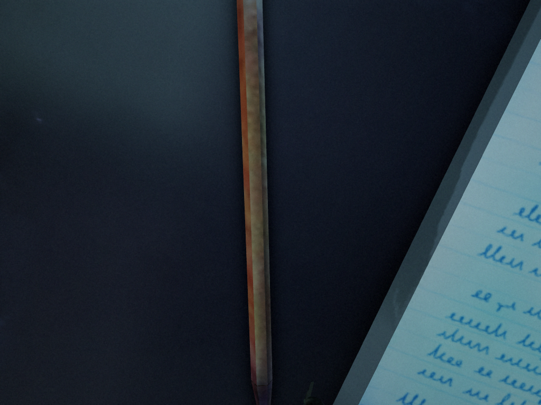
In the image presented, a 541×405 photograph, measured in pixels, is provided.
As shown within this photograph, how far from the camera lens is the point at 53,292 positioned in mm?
130

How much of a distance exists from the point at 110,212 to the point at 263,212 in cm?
5.3

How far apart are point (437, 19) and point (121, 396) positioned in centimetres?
17.9

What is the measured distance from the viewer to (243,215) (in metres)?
0.131

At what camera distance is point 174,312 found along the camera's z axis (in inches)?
5.32

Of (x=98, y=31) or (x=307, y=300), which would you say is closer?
(x=98, y=31)

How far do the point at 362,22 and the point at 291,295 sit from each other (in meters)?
0.100

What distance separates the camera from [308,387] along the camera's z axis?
0.146m

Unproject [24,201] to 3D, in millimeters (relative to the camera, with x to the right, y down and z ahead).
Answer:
(-84, 0, 123)

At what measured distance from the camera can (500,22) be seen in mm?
126

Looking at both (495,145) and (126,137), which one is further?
(126,137)

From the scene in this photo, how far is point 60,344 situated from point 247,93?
113 mm

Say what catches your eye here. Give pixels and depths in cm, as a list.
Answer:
- pencil (259, 238): 12.6 cm

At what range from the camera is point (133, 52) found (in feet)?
0.387

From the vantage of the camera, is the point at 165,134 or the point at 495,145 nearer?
the point at 495,145

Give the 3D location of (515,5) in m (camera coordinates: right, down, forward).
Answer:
(0.084, -0.068, 0.125)

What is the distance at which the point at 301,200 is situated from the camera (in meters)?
0.131

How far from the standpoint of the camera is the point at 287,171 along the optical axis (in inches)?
5.08
